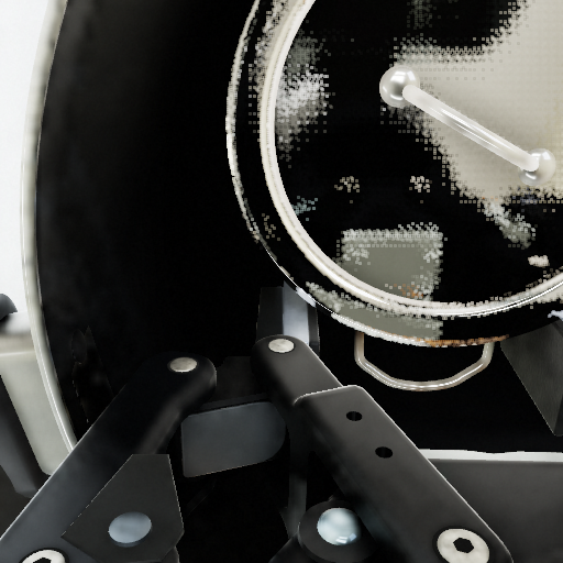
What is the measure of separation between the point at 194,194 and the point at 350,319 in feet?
0.252

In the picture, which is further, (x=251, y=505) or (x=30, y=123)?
(x=251, y=505)

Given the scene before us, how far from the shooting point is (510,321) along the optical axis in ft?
0.462

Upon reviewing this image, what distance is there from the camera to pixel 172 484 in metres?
0.089

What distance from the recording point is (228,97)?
119 millimetres

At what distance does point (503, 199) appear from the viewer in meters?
0.132

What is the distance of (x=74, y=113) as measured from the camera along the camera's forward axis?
11.3 centimetres

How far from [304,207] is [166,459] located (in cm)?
6.0

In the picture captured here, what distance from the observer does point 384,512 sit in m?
0.079

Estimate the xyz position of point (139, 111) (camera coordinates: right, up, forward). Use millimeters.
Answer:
(-35, 42, 158)

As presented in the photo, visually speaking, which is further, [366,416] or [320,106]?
[320,106]

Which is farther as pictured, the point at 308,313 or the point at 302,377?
the point at 308,313

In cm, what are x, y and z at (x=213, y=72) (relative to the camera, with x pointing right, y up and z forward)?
(-1.9, 6.0, 18.2)

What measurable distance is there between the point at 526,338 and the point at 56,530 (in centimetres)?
11.8

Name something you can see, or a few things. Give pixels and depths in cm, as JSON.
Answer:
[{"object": "steel pot", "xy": [432, 386], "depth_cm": 16.0}]

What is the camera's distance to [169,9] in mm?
153

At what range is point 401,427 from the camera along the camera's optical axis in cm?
23.3
